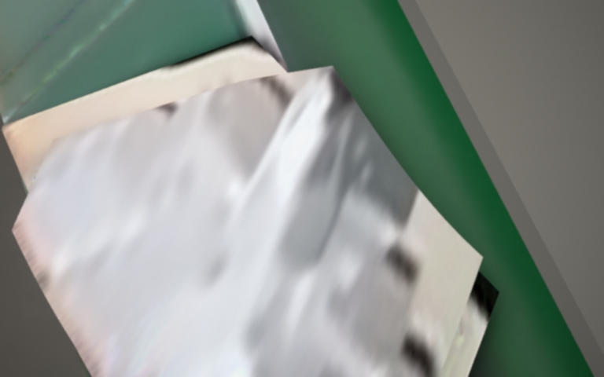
Where along the depth axis is the surface at 285,144, counting from the camera? (in metres)

1.37 m.

Where along the depth axis is the surface at 266,118, counting from the camera? (in metres)

1.39 m.

Where along the depth axis is the surface at 237,40, counting from the camera? (in metres)

1.46 m.

Where along the depth axis is the surface at 134,173, counting from the camera? (in metres)

1.36 m.

